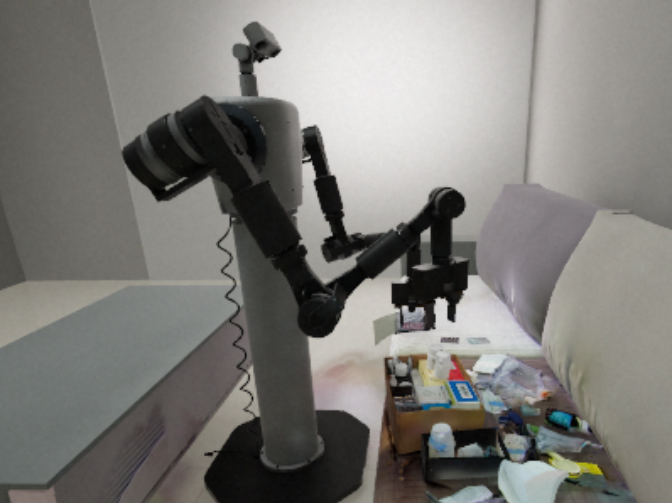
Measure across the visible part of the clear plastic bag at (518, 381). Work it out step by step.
Actual size ≈ 13.2 cm
Endpoints: (495, 369), (540, 393)
Size in pixels = √((540 - 495)² + (393 - 369)²) = 51 px
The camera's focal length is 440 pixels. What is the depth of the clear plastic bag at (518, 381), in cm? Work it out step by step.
Distance from the camera = focal length · actual size / size in pixels = 440 · 13.2 / 51 = 113.9 cm
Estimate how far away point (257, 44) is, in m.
1.055
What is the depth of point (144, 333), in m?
1.433
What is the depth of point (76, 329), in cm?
147.5
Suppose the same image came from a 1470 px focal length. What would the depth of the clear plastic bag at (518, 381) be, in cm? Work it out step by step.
Distance from the camera = focal length · actual size / size in pixels = 1470 · 13.2 / 51 = 380.5 cm
